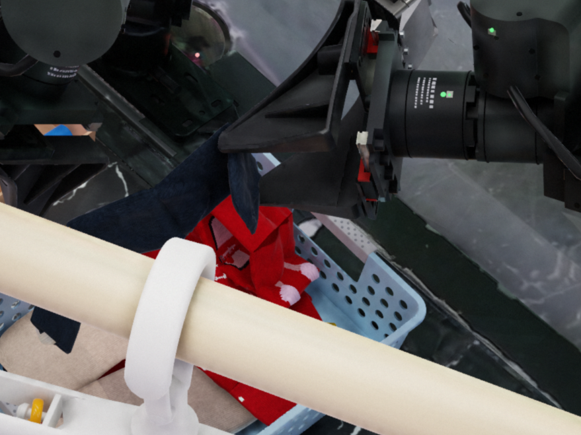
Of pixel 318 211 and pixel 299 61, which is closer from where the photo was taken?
pixel 318 211

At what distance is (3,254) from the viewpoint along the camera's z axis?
1.483 ft

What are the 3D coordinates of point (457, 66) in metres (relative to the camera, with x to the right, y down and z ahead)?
(0.158, -0.143, 1.334)

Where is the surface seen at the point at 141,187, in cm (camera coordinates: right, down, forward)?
(-12.5, -2.6, 119.0)

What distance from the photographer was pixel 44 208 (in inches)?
32.99

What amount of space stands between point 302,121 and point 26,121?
0.657 feet

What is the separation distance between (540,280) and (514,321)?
5.2 cm

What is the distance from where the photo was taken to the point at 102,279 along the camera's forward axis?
0.450 metres

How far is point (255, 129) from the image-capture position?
0.894m

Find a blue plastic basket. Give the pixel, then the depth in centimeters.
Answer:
(334,309), 114.4 centimeters

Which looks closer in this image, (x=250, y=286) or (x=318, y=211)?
(x=318, y=211)

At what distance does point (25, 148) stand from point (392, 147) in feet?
0.849

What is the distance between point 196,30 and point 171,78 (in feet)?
0.321

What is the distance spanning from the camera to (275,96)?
89.7cm

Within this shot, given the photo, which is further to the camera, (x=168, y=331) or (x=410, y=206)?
(x=410, y=206)

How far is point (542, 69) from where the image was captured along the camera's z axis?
0.841m

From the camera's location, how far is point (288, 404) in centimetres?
106.2

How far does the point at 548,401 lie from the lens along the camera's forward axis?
1.132m
